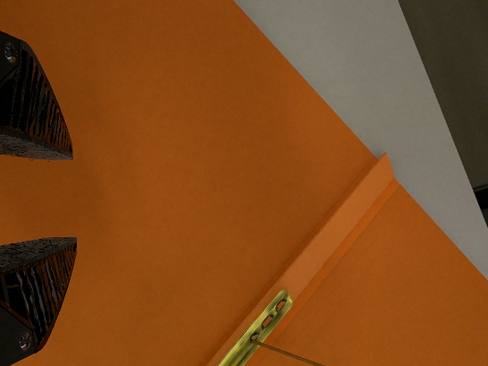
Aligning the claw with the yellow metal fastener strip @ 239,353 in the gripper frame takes 2.1 in right and 3.0 in down.
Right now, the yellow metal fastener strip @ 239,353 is 4.6 in from the gripper tips.
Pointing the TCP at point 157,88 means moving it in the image up.
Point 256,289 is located 4.7 in from the end effector's fingertips.
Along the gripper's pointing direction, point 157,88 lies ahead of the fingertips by 3.6 in.
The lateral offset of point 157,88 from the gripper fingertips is 0.3 in right.
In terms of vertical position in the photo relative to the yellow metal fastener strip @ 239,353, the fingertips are further up.
